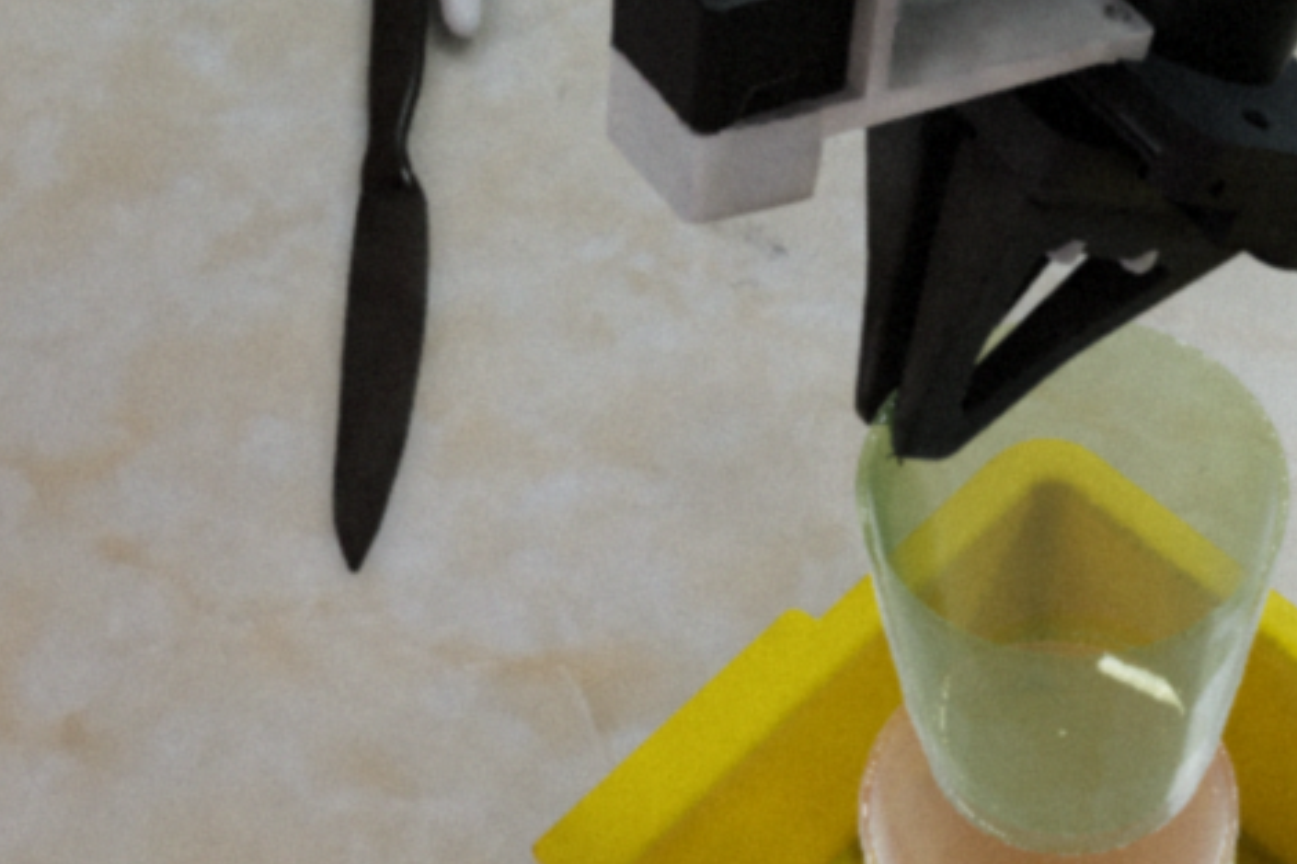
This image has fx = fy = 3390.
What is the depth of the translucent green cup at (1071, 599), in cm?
66.8
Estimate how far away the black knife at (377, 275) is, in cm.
97.5
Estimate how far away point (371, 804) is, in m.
0.889
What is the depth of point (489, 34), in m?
1.010
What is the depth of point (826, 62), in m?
0.569
